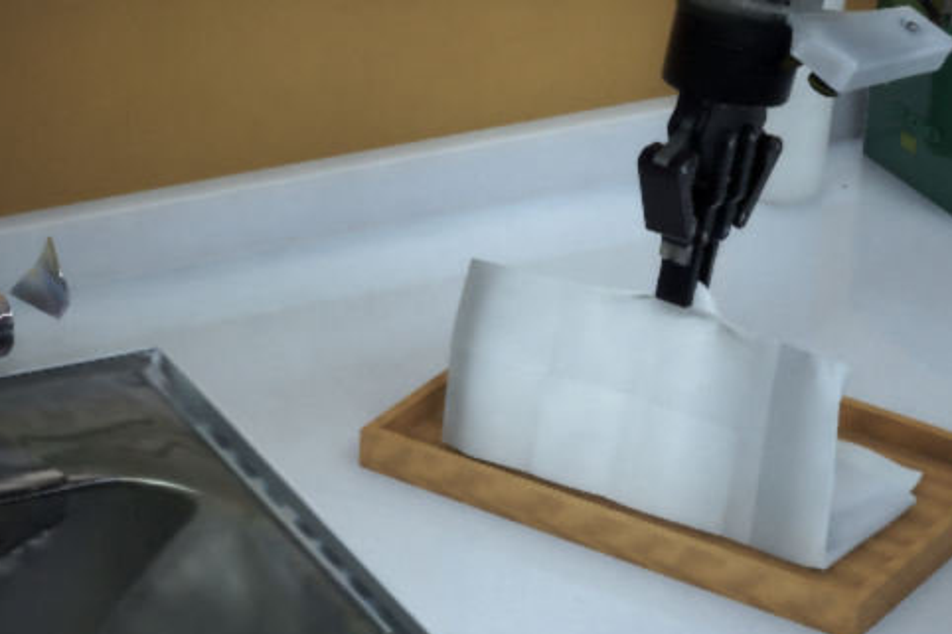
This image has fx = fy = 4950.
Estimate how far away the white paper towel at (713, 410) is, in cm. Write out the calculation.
Actual size ≈ 28.5 cm
Edge pixels: (454, 325), (920, 479)
Size in the image = √((920 - 454)² + (479 - 325)²) = 491 px
Depth = focal length · actual size / size in the image = 4950 · 28.5 / 491 = 287.3 cm
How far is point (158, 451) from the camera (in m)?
2.926
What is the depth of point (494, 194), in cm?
320.0
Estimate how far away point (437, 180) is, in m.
3.173
